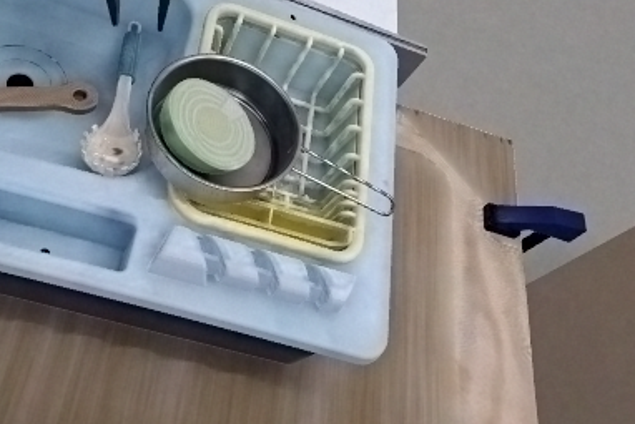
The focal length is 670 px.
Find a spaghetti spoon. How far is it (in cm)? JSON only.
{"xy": [115, 133], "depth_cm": 44.4}
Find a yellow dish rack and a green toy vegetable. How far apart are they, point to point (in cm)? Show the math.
Yellow dish rack: at (261, 228), depth ≈ 41.8 cm
Green toy vegetable: at (200, 140), depth ≈ 38.6 cm
Gap across the image ≈ 6.4 cm
Depth gap = 41.8 - 38.6 = 3.2 cm
Total distance = sqrt(gap across the image^2 + depth gap^2) = sqrt(6.4^2 + 3.2^2) = 7.2 cm
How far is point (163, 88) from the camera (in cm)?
42.3
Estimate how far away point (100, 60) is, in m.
0.51
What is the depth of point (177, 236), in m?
0.38
